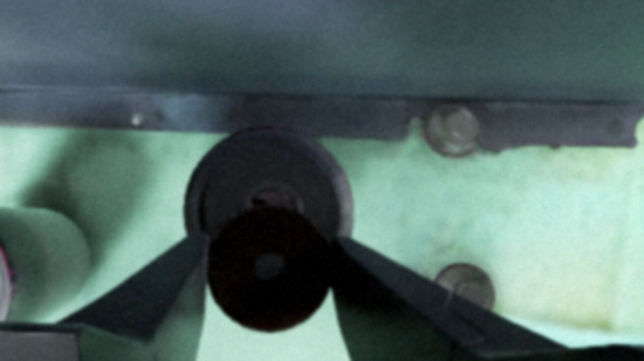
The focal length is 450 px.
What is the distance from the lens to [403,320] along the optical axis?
7.7 centimetres

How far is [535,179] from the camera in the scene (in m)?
0.264

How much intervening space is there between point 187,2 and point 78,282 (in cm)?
13.6

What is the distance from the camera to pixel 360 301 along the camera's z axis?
0.092 m

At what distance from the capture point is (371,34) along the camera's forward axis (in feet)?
0.560

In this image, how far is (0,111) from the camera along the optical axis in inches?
7.71

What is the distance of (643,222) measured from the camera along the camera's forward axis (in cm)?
27.6

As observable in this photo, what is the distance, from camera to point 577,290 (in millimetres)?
264

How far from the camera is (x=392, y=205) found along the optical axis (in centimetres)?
24.5

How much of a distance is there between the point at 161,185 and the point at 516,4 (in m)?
0.162

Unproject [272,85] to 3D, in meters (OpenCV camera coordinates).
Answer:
(-0.027, -0.047, 0.218)

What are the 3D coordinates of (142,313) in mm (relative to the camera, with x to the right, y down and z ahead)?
(-27, 19, 61)

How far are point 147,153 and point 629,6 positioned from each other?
0.192 metres

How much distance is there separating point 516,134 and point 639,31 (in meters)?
0.081
